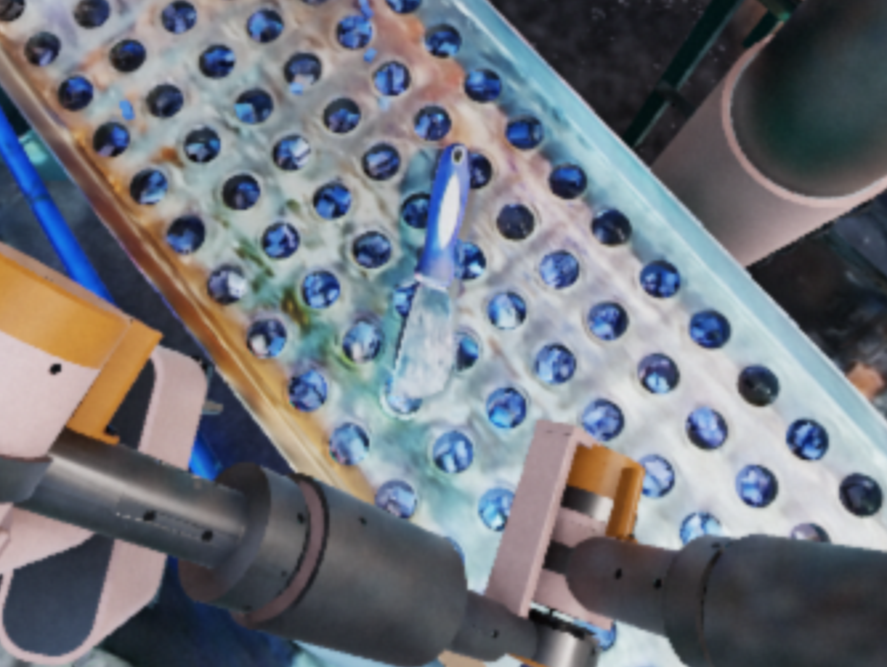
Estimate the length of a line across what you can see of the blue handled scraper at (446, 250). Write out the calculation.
Actual size ≈ 21.2 cm
Endpoints: (416, 398), (467, 149)
Apparent size = √((467 - 416)² + (398 - 149)²) = 254 px
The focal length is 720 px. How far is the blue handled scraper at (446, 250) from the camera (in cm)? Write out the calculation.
Depth = focal length × actual size / apparent size = 720 × 21.2 / 254 = 60.1 cm
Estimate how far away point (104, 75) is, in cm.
64.6
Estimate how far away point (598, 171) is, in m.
0.619
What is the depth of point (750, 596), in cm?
27.0
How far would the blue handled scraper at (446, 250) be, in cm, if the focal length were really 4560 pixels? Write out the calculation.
Depth = focal length × actual size / apparent size = 4560 × 21.2 / 254 = 380.6 cm
